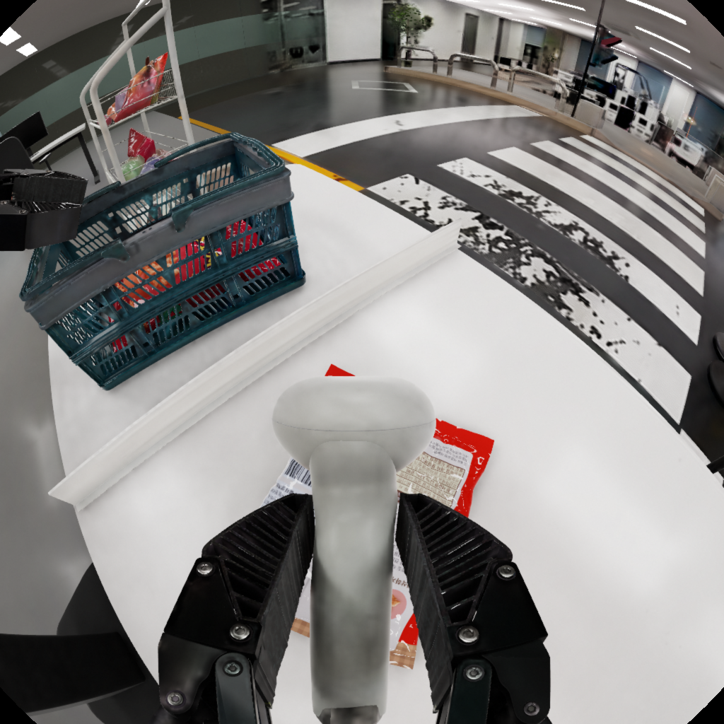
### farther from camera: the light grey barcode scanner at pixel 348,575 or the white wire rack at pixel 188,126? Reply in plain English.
The more distant is the white wire rack.

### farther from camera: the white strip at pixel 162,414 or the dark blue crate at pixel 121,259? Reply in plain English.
The more distant is the white strip.

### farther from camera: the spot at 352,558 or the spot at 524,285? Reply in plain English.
The more distant is the spot at 524,285.

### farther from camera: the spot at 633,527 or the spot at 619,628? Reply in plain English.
The more distant is the spot at 633,527.

